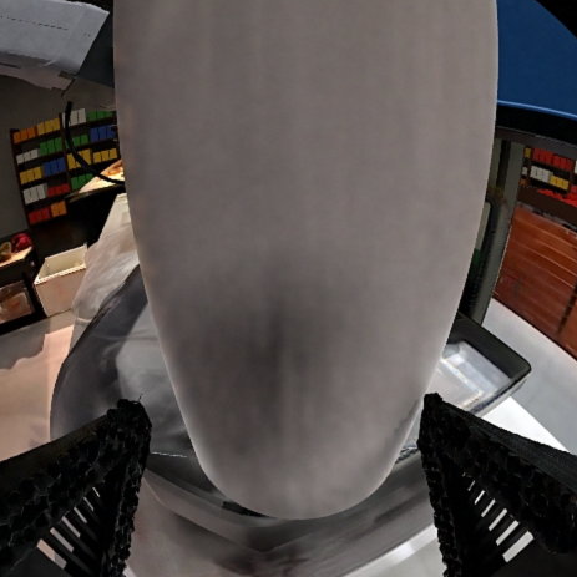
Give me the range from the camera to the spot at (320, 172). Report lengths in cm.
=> 5.0
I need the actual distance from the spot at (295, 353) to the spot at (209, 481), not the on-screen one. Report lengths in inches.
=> 4.4
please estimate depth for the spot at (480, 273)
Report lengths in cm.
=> 32.5
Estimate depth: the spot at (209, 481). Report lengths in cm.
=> 13.3
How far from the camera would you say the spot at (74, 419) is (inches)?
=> 6.4
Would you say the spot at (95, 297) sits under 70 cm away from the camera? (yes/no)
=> yes
